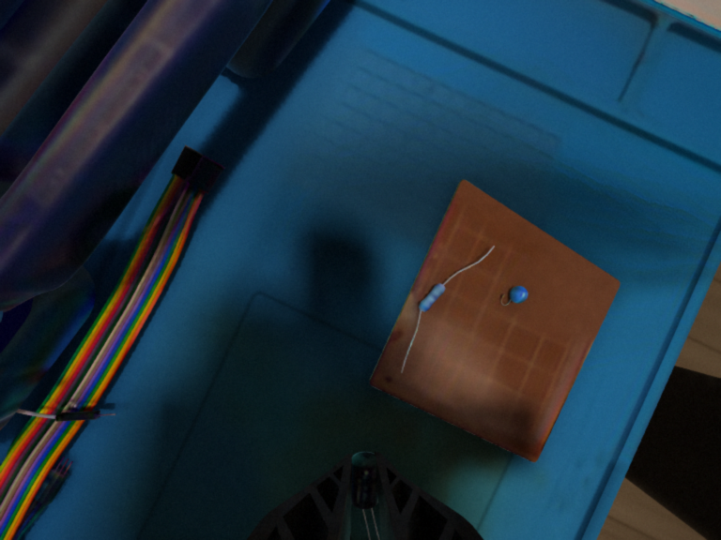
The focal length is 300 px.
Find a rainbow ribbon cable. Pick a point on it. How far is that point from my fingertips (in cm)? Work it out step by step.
Where the fingertips would meet: at (364, 479), depth ≈ 9.7 cm
Rainbow ribbon cable: at (111, 322), depth ≈ 11.6 cm
Forward = object depth - fingertip depth = 11.6 - 9.7 = 1.9 cm
Right of the fingertips ≈ -9.8 cm
Down from the fingertips ≈ -4.7 cm
Total distance = √(forward² + right² + down²) = √(1.9² + (-9.8)² + (-4.7)²) = 11.0 cm
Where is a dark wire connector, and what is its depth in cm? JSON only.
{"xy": [54, 474], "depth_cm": 11.5}
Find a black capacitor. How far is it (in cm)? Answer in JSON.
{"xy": [360, 493], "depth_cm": 8.9}
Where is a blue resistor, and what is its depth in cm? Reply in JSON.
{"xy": [435, 292], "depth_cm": 11.2}
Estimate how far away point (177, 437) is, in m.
0.12
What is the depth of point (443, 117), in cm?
12.2
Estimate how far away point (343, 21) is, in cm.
12.3
